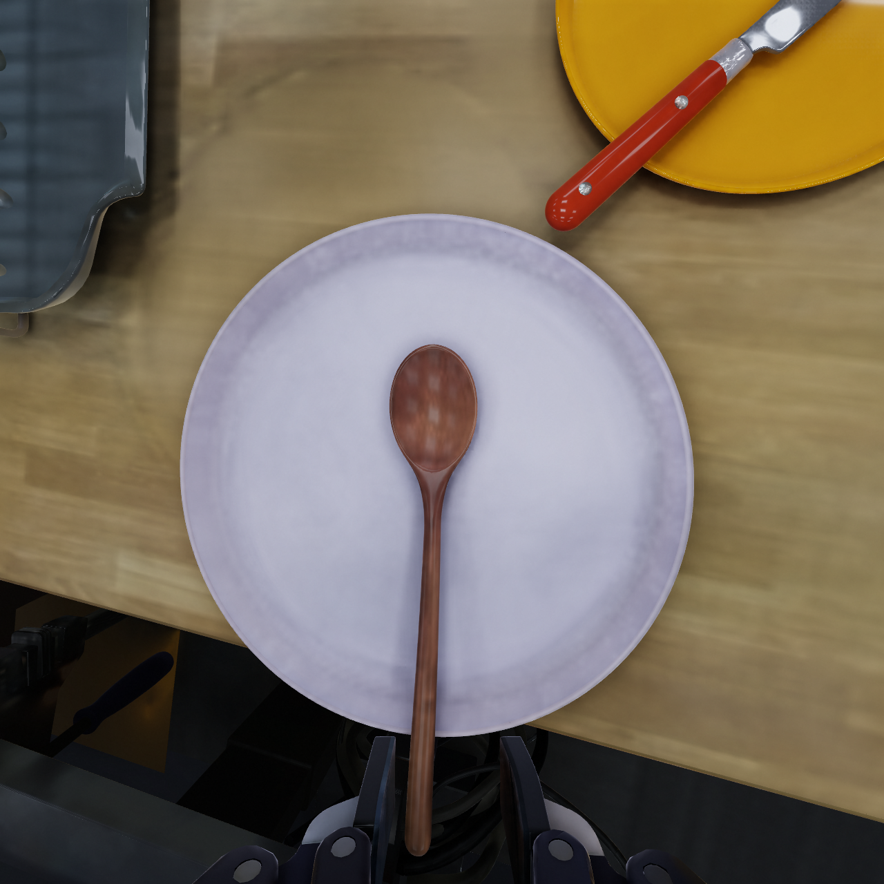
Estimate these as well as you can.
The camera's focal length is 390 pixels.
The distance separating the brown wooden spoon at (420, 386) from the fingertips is 6 inches.
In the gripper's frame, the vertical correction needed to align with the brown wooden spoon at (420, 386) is 6 inches up.
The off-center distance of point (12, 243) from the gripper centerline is 9 inches to the left.
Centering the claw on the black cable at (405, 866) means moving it 1 inch to the left and 4 inches down.
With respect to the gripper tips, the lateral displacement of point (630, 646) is 3 inches to the right.
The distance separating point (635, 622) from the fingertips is 4 inches.
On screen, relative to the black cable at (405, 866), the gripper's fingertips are higher.
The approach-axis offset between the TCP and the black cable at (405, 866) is 4 inches.
